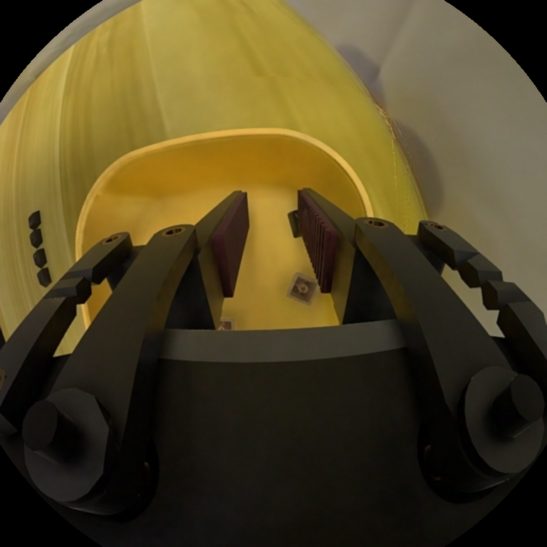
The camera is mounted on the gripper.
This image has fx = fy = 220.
the beige key cap at pixel column 298, row 288 distance to camera (centimetres) = 14.6
the spot at pixel column 292, row 247 distance from lens (centimetres) = 14.9
the spot at pixel column 192, row 140 to the beige key cap at pixel column 298, row 288 dist (centimetres) = 10.8
the spot at pixel column 317, row 191 z-depth (centimetres) = 12.6
